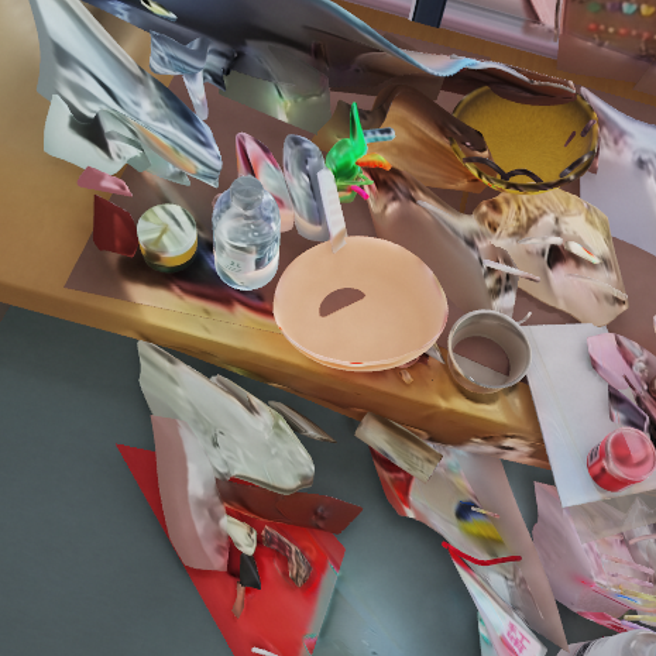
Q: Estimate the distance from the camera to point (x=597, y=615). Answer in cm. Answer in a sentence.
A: It's 89.6 cm away.
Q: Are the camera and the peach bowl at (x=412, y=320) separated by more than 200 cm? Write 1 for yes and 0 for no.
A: 0
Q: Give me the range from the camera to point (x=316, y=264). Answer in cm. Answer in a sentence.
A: I'd estimate 95.4 cm.
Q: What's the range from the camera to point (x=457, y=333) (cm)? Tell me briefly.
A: 92.9 cm, roughly.
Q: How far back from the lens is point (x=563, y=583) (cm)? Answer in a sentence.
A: The depth is 93.3 cm.
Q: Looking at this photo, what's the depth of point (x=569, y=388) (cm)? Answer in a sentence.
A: The depth is 91.6 cm.
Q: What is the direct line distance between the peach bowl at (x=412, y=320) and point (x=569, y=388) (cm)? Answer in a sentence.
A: It's about 20.4 cm.
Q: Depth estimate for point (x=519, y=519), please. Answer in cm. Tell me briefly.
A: Roughly 95.9 cm from the viewpoint.
